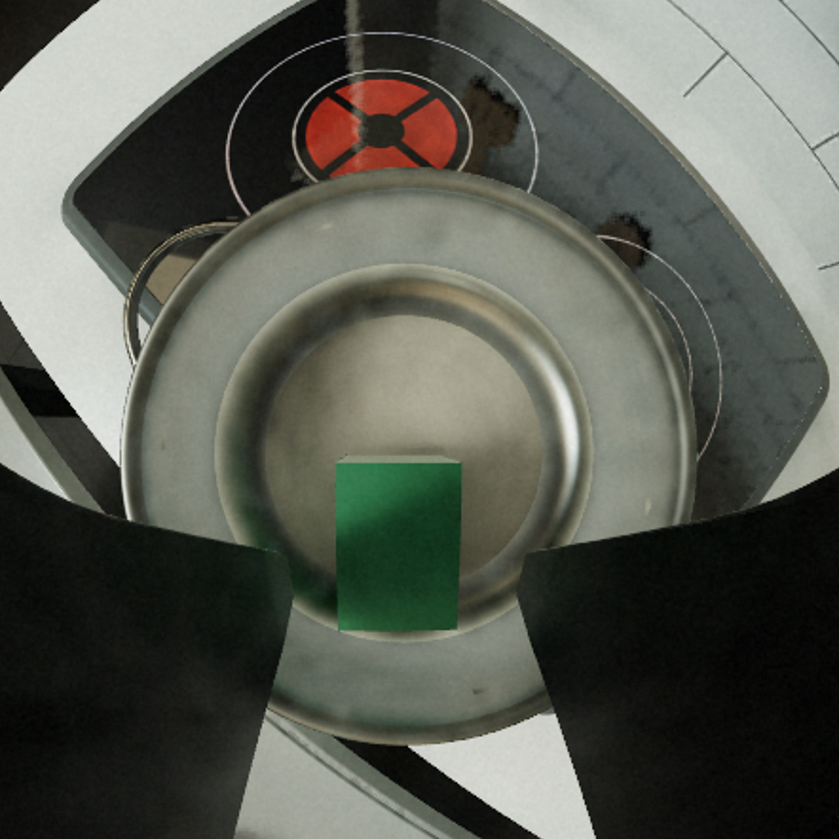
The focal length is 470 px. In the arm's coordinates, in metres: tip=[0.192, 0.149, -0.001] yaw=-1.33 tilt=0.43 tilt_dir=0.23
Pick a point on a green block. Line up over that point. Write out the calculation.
Green block: pixel (372, 519)
Going straight down, the gripper lands at: (405, 566)
Error right in the image ≈ -0.007 m
Error up in the image ≈ 0.010 m
Image right, in the arm's axes = (cos(yaw), sin(yaw)) = (cos(-1.33), sin(-1.33)) = (0.238, -0.971)
Image up, in the arm's axes = (-sin(yaw), cos(yaw)) = (0.971, 0.238)
Move = error right × image right + error up × image up = -0.007 × (0.238, -0.971) + 0.010 × (0.971, 0.238) = (0.008, 0.009) m
New position = tip + move = (0.192, 0.149) + (0.008, 0.009) = (0.200, 0.158) m
Length of the move = √(0.008² + 0.009²) = 0.012 m
Lined up to begin with (within 0.02 m)? 0.012 < 0.02, so yes
